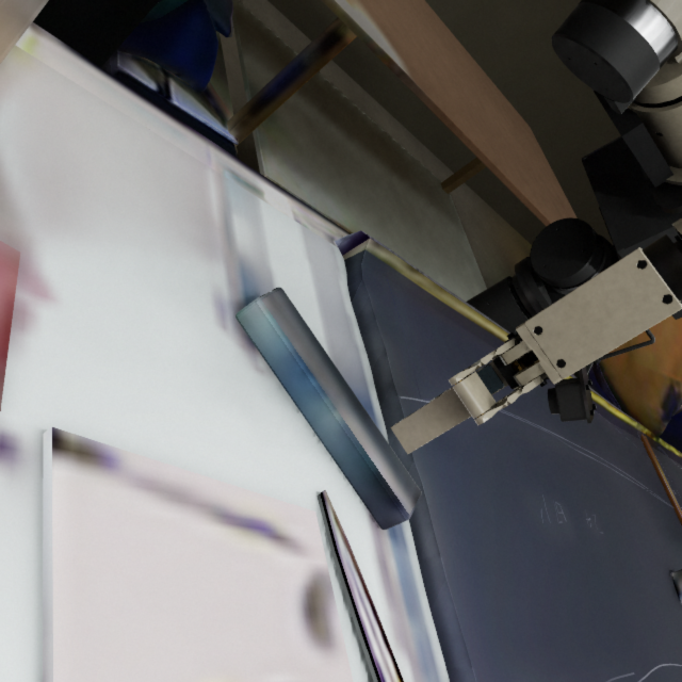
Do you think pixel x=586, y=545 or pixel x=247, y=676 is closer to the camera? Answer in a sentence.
Of pixel x=586, y=545 and pixel x=247, y=676, the shallower in depth is pixel x=247, y=676.
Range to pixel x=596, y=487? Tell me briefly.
The camera is separated from pixel x=596, y=487 by 37.2 in.
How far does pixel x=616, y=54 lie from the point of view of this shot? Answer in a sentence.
Seen from the camera, pixel x=616, y=54 lies at a depth of 25.6 in.
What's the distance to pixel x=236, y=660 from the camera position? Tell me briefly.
The depth at pixel x=236, y=660 is 13.8 in.
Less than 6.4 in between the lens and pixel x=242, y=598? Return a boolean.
False
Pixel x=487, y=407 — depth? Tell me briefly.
The camera is separated from pixel x=487, y=407 by 15.2 in.
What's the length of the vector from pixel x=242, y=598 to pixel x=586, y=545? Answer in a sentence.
Taking depth into account, pixel x=242, y=598 and pixel x=586, y=545 are 22.1 in apart.
